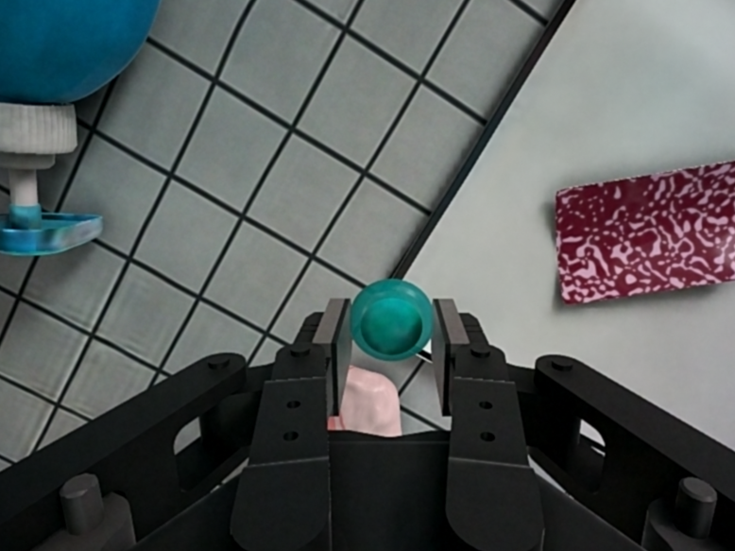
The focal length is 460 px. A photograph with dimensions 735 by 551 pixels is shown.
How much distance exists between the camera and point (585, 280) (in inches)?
8.38

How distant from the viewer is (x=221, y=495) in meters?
0.07

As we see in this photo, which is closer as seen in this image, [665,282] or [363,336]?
[363,336]

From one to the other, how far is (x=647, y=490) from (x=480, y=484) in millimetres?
41

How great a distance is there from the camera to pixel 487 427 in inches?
3.06

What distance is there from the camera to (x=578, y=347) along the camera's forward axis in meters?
0.23

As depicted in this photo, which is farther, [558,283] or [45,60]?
[558,283]

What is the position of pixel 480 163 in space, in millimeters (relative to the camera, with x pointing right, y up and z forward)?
(51, 51, 200)

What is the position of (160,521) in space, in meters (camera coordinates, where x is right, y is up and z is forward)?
(-0.040, -0.047, 0.094)

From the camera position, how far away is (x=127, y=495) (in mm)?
87

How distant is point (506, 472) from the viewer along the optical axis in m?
0.06

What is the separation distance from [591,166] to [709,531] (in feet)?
0.53

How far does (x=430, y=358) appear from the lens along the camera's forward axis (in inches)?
9.12

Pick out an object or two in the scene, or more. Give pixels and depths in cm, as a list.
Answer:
- small teal disc (399, 311): 14.9 cm

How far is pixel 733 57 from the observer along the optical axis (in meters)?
0.18

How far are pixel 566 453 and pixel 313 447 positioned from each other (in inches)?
2.59

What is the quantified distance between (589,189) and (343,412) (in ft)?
0.51

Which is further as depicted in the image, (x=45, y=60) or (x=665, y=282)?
(x=665, y=282)
